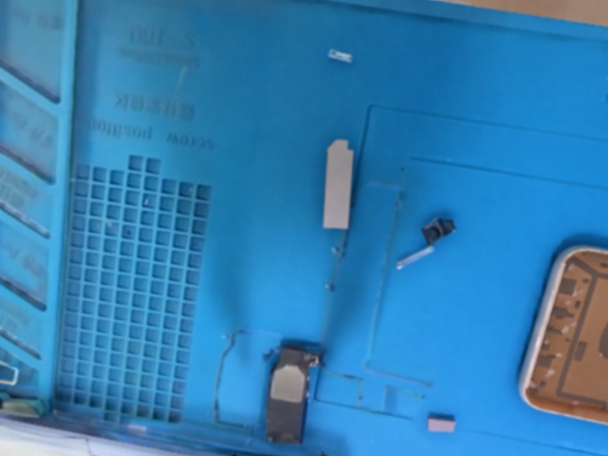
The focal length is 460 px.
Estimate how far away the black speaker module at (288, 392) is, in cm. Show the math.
Actual size: about 1.9 cm
Opposite edges: (268, 388), (308, 397)
Size in the image = sqrt((308 - 268)^2 + (397 - 388)^2) = 41 px
Distance = focal length * actual size / size in the image = 460 * 1.9 / 41 = 21.3 cm
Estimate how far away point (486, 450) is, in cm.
21.5
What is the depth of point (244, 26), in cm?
19.3
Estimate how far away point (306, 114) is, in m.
0.197
